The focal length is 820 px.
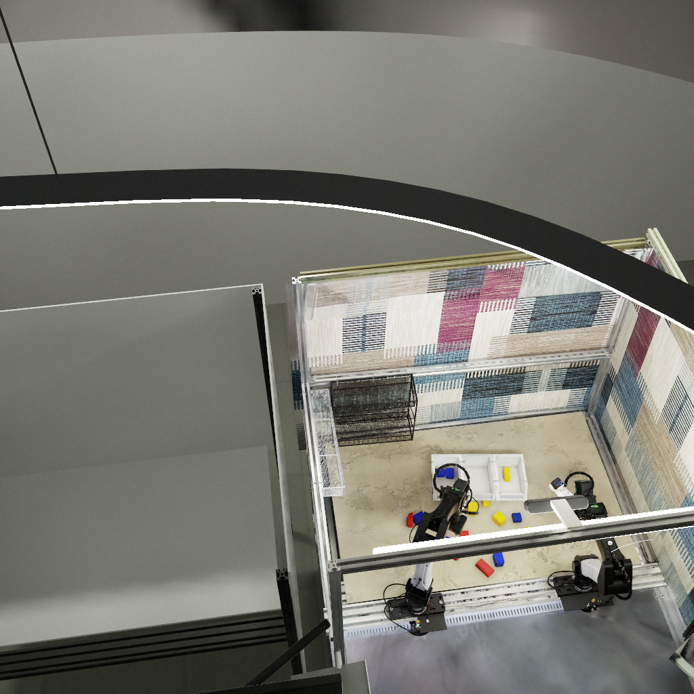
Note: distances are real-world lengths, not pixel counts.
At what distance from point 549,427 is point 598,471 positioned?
26.8 cm

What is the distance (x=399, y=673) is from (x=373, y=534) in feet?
1.716

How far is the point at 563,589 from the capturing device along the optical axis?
2.950 meters

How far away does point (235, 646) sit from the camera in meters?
2.862

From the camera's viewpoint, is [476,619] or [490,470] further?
[490,470]

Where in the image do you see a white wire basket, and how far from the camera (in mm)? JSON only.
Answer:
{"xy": [335, 438], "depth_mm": 2974}

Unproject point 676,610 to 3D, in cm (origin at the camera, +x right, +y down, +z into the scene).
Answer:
(116.8, 93.3, 291.2)

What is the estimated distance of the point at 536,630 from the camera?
286.7cm

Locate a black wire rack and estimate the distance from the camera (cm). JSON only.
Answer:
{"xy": [350, 411], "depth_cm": 309.1}

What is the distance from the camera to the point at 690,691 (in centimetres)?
272.6

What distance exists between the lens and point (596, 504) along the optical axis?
9.092 feet

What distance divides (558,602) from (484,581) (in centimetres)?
26.7

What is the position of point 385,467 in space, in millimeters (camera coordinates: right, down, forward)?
(154, 487, 3306)

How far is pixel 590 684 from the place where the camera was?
274.6cm

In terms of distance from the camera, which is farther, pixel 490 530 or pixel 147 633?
pixel 490 530

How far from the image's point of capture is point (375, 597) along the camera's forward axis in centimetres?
295.3

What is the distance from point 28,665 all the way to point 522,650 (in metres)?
1.692

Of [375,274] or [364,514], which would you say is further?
[364,514]

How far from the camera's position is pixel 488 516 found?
3.158 metres
